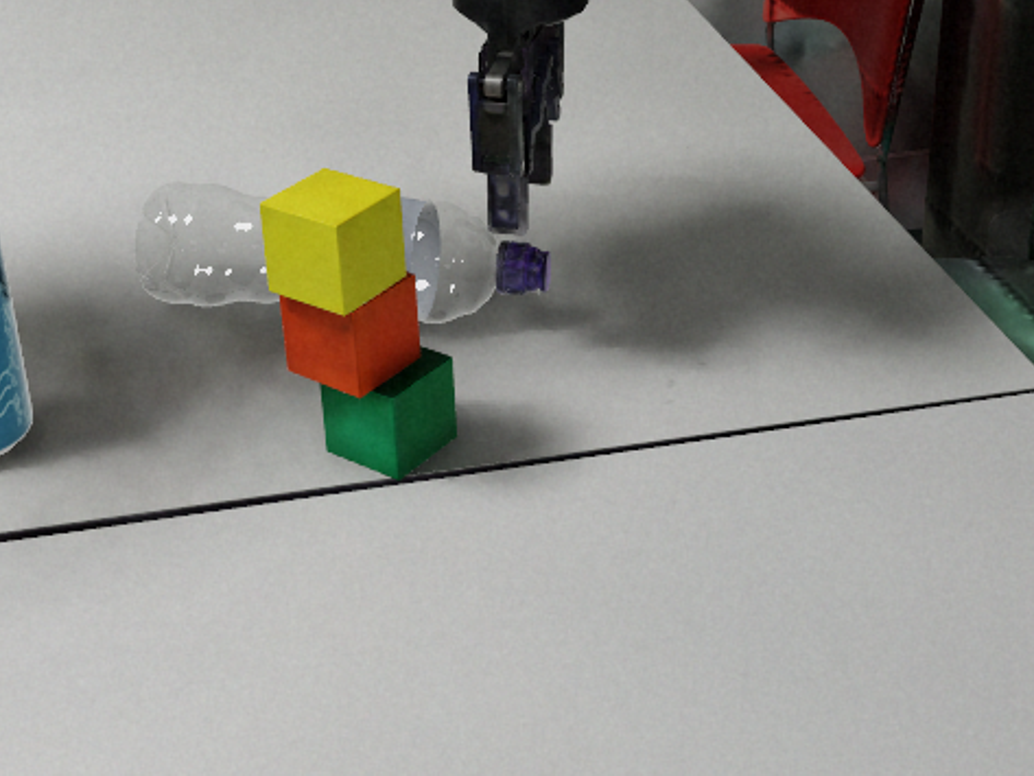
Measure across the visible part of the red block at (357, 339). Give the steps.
Actual span: about 6.9 cm
Edge pixels: (286, 353), (419, 327)
Span in the image = sqrt((419 - 286)^2 + (353 - 327)^2) = 136 px
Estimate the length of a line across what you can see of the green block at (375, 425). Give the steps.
Actual span: about 7.2 cm
Edge pixels: (326, 444), (454, 396)
Span in the image = sqrt((454 - 326)^2 + (444 - 396)^2) = 137 px
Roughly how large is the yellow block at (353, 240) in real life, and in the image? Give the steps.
Actual span: about 6.9 cm
Edge pixels: (264, 247), (404, 237)
Span in the image = sqrt((404 - 264)^2 + (247 - 237)^2) = 140 px
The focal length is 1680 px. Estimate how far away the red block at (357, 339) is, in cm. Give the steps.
Distance from the camera = focal length * actual span / span in the image = 1680 * 6.9 / 136 = 85.2 cm
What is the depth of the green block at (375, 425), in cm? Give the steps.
Distance from the camera = focal length * actual span / span in the image = 1680 * 7.2 / 137 = 88.3 cm
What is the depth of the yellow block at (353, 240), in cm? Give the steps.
Distance from the camera = focal length * actual span / span in the image = 1680 * 6.9 / 140 = 82.8 cm
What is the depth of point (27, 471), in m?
0.880
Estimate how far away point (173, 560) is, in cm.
80.9
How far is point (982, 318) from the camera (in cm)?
100.4
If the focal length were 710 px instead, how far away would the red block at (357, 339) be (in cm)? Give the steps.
Distance from the camera = focal length * actual span / span in the image = 710 * 6.9 / 136 = 36.0 cm
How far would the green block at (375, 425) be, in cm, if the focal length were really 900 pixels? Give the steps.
Distance from the camera = focal length * actual span / span in the image = 900 * 7.2 / 137 = 47.3 cm
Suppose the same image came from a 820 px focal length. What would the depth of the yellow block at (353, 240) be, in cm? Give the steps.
Distance from the camera = focal length * actual span / span in the image = 820 * 6.9 / 140 = 40.4 cm
